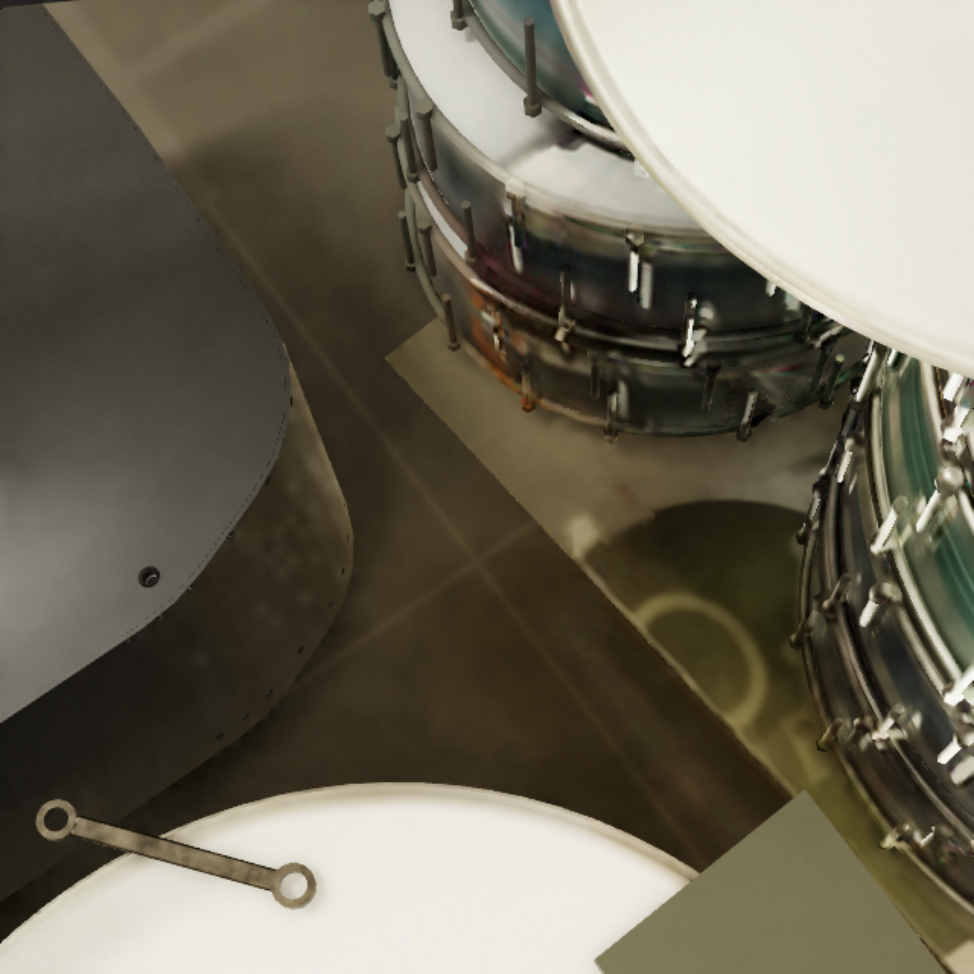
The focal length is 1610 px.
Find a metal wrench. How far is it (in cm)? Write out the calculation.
Location: (189, 859)
Edges: (36, 817), (316, 892)
Size in pixels = √((316 − 36)² + (892 − 817)²) = 290 px
Physical size ≈ 14.5 cm
Depth = focal length × physical size / size in pixels = 1610 × 14.5 / 290 = 80.5 cm
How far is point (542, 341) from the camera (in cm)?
124.5
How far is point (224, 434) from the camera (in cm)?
95.1
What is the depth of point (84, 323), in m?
0.983
